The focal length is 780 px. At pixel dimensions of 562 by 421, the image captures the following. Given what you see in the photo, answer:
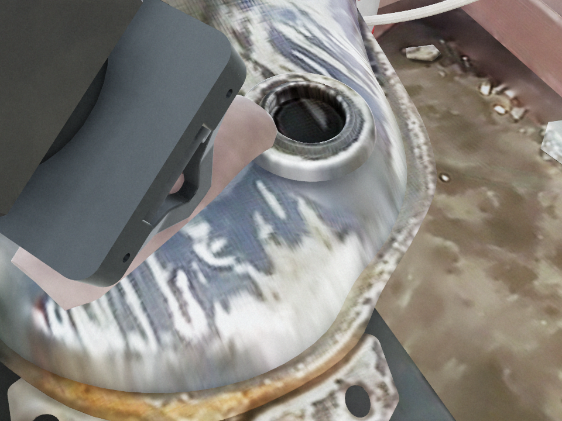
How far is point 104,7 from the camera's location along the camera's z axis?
0.494ft

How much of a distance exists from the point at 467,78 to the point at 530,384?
0.359 meters

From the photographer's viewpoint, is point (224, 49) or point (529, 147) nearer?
point (224, 49)

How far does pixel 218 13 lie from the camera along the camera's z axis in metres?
0.386

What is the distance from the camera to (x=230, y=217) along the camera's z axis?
32.7cm

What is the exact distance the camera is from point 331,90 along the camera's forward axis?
364 mm

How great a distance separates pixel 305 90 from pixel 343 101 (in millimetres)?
20

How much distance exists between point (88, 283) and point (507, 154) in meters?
0.662

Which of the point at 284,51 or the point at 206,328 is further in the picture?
the point at 284,51

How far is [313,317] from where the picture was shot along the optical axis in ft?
1.132

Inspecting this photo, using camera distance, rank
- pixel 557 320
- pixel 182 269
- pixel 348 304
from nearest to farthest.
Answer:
pixel 182 269 → pixel 348 304 → pixel 557 320

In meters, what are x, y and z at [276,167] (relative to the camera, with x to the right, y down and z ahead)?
(-0.002, -0.019, 0.340)

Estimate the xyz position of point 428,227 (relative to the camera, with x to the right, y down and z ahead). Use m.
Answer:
(0.135, 0.016, 0.712)

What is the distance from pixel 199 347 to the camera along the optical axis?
1.053 feet

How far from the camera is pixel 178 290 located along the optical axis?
31.5 centimetres

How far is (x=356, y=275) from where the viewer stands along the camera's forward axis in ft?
1.223

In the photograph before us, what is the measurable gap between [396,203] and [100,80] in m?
0.241
